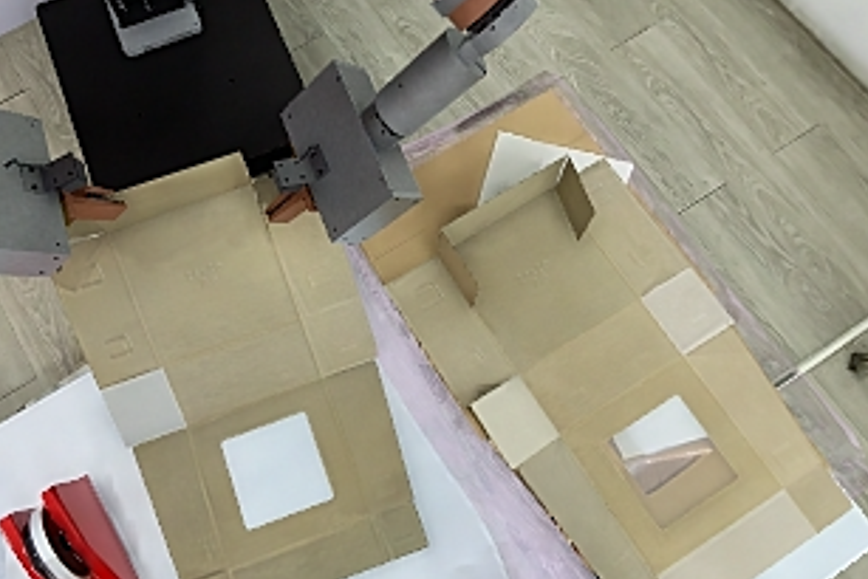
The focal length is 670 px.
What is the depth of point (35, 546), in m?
0.63
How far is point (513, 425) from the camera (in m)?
0.69
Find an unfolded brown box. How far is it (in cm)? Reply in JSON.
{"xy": [569, 289], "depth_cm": 74.5}
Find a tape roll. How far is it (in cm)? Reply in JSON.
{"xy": [43, 543], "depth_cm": 62.8}
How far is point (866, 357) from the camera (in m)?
1.53
